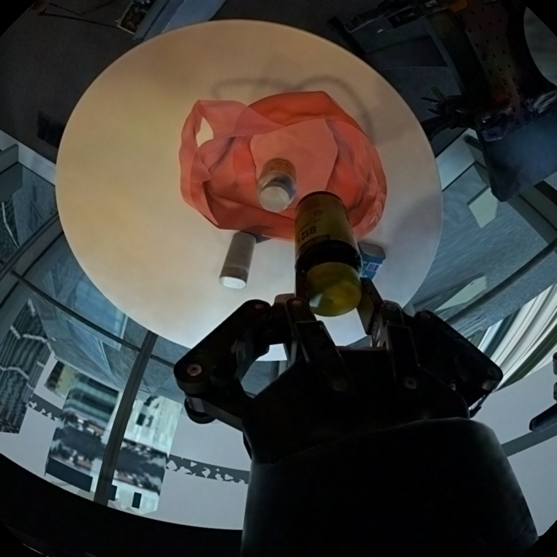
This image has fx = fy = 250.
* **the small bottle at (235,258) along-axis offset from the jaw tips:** 23.3 cm
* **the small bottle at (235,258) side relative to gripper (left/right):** left
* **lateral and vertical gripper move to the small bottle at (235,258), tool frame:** left 11.9 cm; down 7.1 cm
